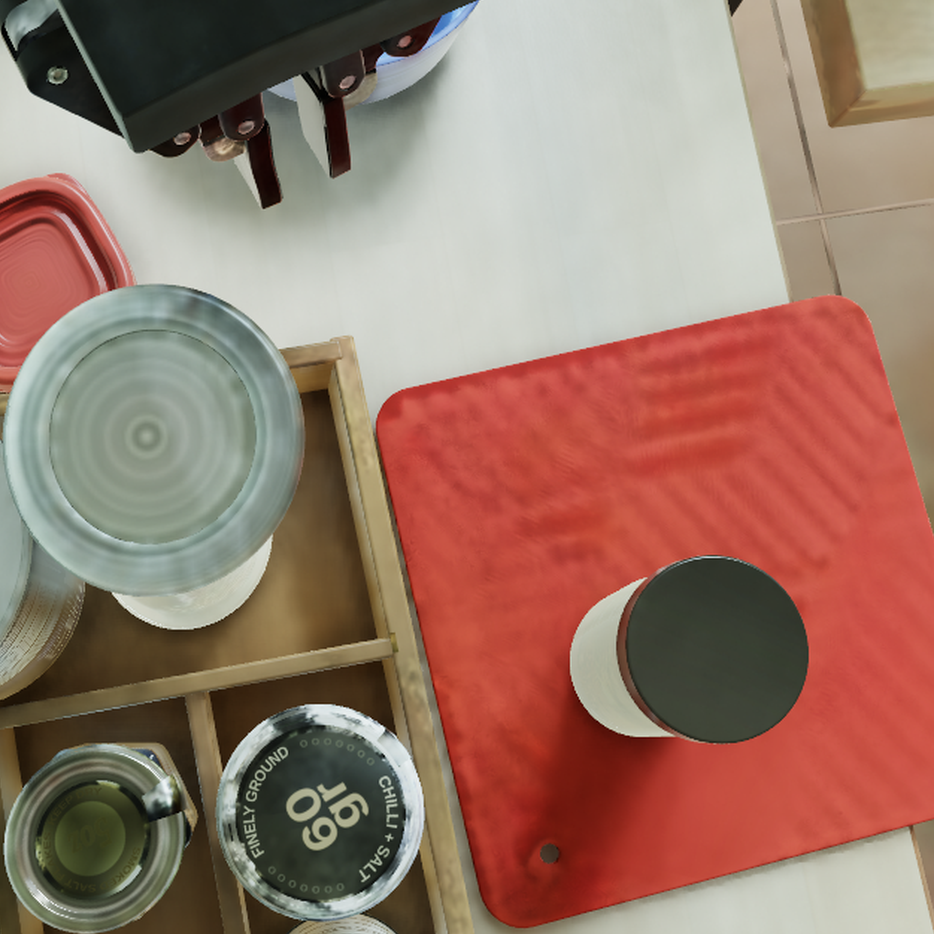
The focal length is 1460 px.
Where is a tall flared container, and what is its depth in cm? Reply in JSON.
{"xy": [190, 418], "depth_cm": 30.3}
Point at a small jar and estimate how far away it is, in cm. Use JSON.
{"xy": [79, 822], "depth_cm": 39.5}
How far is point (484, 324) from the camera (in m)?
0.513
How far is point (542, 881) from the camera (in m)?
0.476
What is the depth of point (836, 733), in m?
0.488
